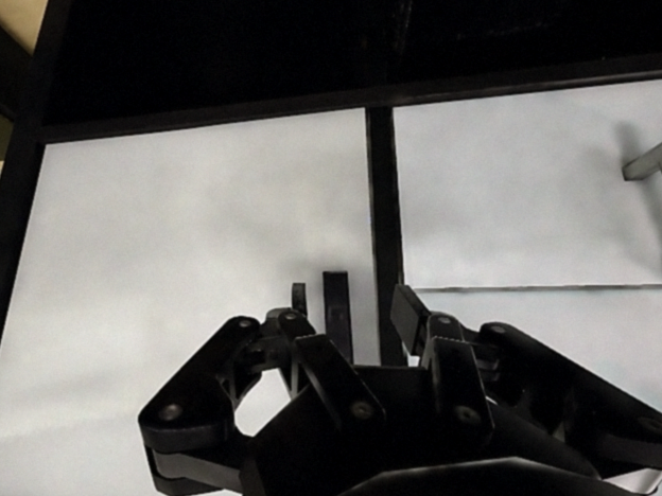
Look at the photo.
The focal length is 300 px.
Prompt: What's the sideways correction so the jaws line up with the surface at 585,146, in cm? No need to be exact.
Response: right: 19 centimeters

Prompt: In the image from the wrist camera, what shift lines the gripper up on the surface at 634,257, in cm? No need to be exact.
Response: right: 20 centimeters; up: 1 centimeter

Prompt: What forward advance puts the fingertips level with the surface at 585,146, in cm? No need to be exact.
Response: 10 centimeters

